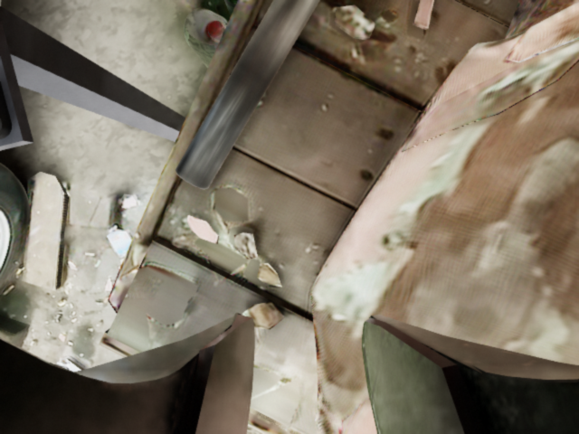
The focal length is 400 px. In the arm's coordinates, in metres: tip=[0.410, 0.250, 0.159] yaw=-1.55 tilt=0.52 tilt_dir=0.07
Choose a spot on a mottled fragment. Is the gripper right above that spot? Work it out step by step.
Mottled fragment: at (359, 22)
Where the gripper would land: (303, 231)
Offset right in the picture ≈ 0.041 m
Offset up in the picture ≈ 0.156 m
Picture right, in the arm's axes = (cos(yaw), sin(yaw)) = (cos(-1.55), sin(-1.55)) = (0.021, -1.000)
Picture up, in the arm's axes = (-sin(yaw), cos(yaw)) = (1.000, 0.021)
Move = offset right × picture right + offset up × picture up = 0.041 × (0.021, -1.000) + 0.156 × (1.000, 0.021) = (0.157, -0.038) m
Target = tip + move = (0.410, 0.250) + (0.157, -0.038) = (0.567, 0.212) m
Distance to move = √(0.157² + (-0.038)²) = 0.162 m
Lined up (within 0.02 m)? 0.162 ≥ 0.02, so no
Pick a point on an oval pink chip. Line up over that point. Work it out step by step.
Oval pink chip: at (204, 231)
Where the gripper would land: (303, 231)
Offset right in the picture ≈ -0.078 m
Offset up in the picture ≈ 0.001 m
Picture right, in the arm's axes = (cos(yaw), sin(yaw)) = (cos(-1.55), sin(-1.55)) = (0.021, -1.000)
Picture up, in the arm's axes = (-sin(yaw), cos(yaw)) = (1.000, 0.021)
Move = offset right × picture right + offset up × picture up = -0.078 × (0.021, -1.000) + 0.001 × (1.000, 0.021) = (-0.001, 0.078) m
Target = tip + move = (0.410, 0.250) + (-0.001, 0.078) = (0.409, 0.328) m
Distance to move = √((-0.001)² + 0.078²) = 0.078 m
Lined up before moving (within 0.02 m)? 0.078 ≥ 0.02, so no
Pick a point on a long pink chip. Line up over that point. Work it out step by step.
Long pink chip: at (419, 18)
Where the gripper would land: (303, 231)
Offset right in the picture ≈ 0.086 m
Offset up in the picture ≈ 0.159 m
Picture right, in the arm's axes = (cos(yaw), sin(yaw)) = (cos(-1.55), sin(-1.55)) = (0.021, -1.000)
Picture up, in the arm's axes = (-sin(yaw), cos(yaw)) = (1.000, 0.021)
Move = offset right × picture right + offset up × picture up = 0.086 × (0.021, -1.000) + 0.159 × (1.000, 0.021) = (0.161, -0.083) m
Target = tip + move = (0.410, 0.250) + (0.161, -0.083) = (0.571, 0.167) m
Distance to move = √(0.161² + (-0.083)²) = 0.181 m
Lined up before moving (within 0.02 m)? 0.181 ≥ 0.02, so no
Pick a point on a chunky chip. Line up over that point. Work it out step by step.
Chunky chip: at (262, 312)
Where the gripper would land: (303, 231)
Offset right in the picture ≈ -0.031 m
Offset up in the picture ≈ -0.062 m
Picture right, in the arm's axes = (cos(yaw), sin(yaw)) = (cos(-1.55), sin(-1.55)) = (0.021, -1.000)
Picture up, in the arm's axes = (-sin(yaw), cos(yaw)) = (1.000, 0.021)
Move = offset right × picture right + offset up × picture up = -0.031 × (0.021, -1.000) + (-0.062) × (1.000, 0.021) = (-0.063, 0.030) m
Target = tip + move = (0.410, 0.250) + (-0.063, 0.030) = (0.347, 0.280) m
Distance to move = √((-0.063)² + 0.030²) = 0.070 m
Lined up before moving (within 0.02 m)? 0.070 ≥ 0.02, so no
